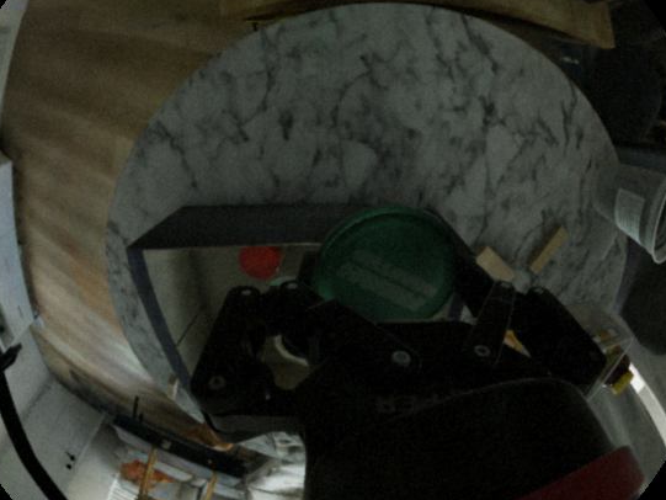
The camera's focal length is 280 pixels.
- Has the wooden block at column 542, row 255 got more than 170 mm of space between it and the camera? Return JSON.
- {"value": true}
- I want to know how far the large plastic tub at column 616, row 200 is from the camera. Answer in mm. Return JSON.
- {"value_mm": 226}
- Relative to the camera, is the point at column 267, row 280 farther off than the point at column 587, row 354? Return JSON.
- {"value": true}
- At what distance from the camera does the point at column 309, row 171 appear? Answer in mm. Return JSON.
- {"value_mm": 289}
- which of the point at column 465, row 42 and the point at column 353, row 235 does the camera see from farther away
Return JSON.
- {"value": "point at column 465, row 42"}
- which is deeper the point at column 265, row 411 or the point at column 488, row 129
Return JSON.
- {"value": "point at column 488, row 129"}
- What's the distance between the wooden block at column 542, row 255 and the large plastic tub at column 616, row 200? Answer in mm. Return JSON.
- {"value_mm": 140}
